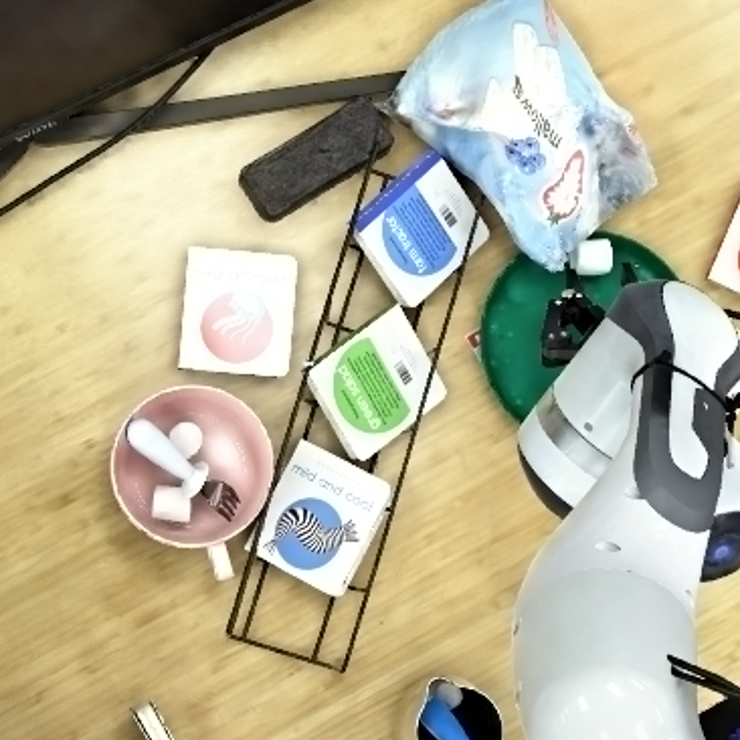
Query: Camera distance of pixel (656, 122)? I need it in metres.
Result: 1.87 meters.
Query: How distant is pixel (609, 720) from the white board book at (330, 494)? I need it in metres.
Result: 0.58 meters.
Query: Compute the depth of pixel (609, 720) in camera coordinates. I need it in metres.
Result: 1.22 meters.
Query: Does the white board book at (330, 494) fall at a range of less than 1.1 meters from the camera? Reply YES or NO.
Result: NO.
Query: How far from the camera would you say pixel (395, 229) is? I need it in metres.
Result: 1.79 meters.
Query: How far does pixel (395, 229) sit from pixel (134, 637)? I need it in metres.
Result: 0.39 meters.
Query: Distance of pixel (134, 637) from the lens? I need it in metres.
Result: 1.78 meters.
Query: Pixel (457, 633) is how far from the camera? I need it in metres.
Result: 1.81 meters.
